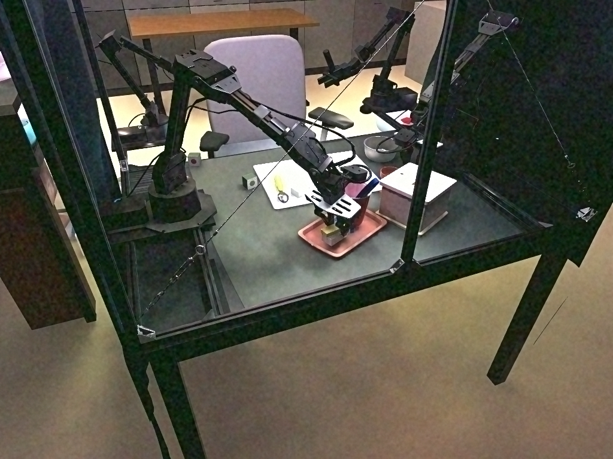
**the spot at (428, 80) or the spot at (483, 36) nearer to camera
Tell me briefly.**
The spot at (483, 36).

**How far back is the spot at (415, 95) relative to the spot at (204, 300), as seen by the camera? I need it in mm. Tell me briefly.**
889mm.

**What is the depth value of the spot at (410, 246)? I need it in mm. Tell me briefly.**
Approximately 927mm.

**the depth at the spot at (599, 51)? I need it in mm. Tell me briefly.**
Close to 1038mm.

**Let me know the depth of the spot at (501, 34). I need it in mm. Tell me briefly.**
Maybe 1155mm.

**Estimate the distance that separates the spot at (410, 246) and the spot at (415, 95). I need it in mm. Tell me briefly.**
Just about 1094mm.

